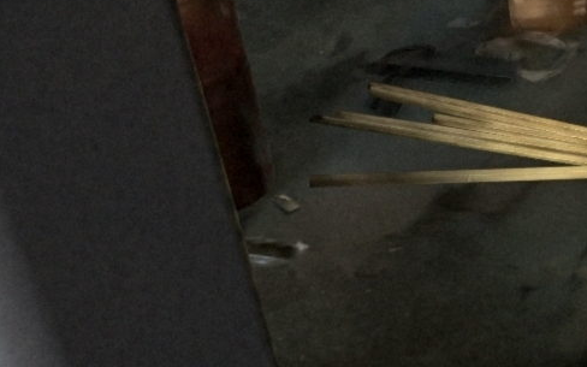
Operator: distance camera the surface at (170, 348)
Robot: 54.1 centimeters.
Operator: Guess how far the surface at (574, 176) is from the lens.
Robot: 105.4 centimeters.
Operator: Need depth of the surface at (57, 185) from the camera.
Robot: 46.7 centimeters.
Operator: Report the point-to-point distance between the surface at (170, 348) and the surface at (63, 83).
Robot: 14.2 centimeters.
